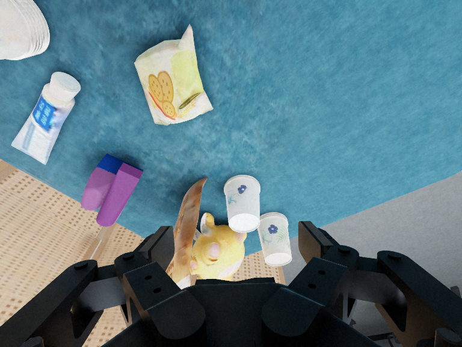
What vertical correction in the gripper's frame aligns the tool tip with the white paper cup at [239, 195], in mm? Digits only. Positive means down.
29

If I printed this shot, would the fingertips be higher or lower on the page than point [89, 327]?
higher

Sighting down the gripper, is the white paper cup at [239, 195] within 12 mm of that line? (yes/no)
no

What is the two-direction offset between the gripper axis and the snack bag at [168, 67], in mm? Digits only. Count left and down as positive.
83, -156

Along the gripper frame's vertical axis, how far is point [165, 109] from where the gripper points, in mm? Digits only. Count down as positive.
-109

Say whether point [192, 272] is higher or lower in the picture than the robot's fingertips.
lower

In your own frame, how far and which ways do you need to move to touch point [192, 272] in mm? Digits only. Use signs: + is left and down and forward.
83, 184, 231

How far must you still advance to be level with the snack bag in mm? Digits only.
130

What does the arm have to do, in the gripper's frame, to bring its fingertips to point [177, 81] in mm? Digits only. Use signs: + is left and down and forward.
75, -141, 136

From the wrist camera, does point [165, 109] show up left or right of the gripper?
left

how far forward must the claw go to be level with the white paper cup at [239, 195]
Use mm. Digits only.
225

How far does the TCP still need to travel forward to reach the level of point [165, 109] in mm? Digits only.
153

